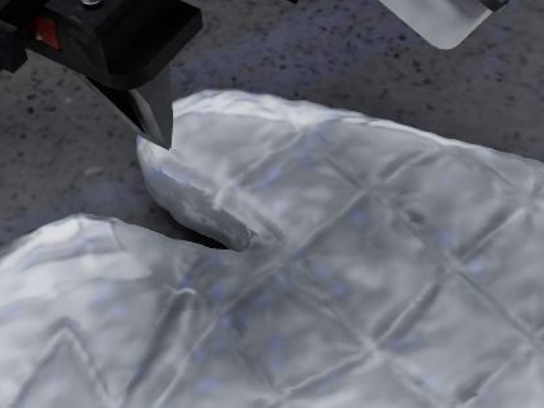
The spot at (291, 262) to the spot at (432, 227), how far? Give it in millimetres.
Answer: About 46 millimeters.
What is the distance between the camera and the spot at (251, 260)? Give it in millimetres.
Answer: About 372 millimeters.
If I'm looking through this camera, how far away is the spot at (395, 273)? Give it in millimetres.
Answer: About 362 millimeters.
Let me check the distance from the spot at (395, 273) to the spot at (174, 71). Give it in millimetres.
Answer: About 133 millimeters.
Is the spot at (174, 71) or the spot at (432, 227) the nearer one?
Answer: The spot at (432, 227).
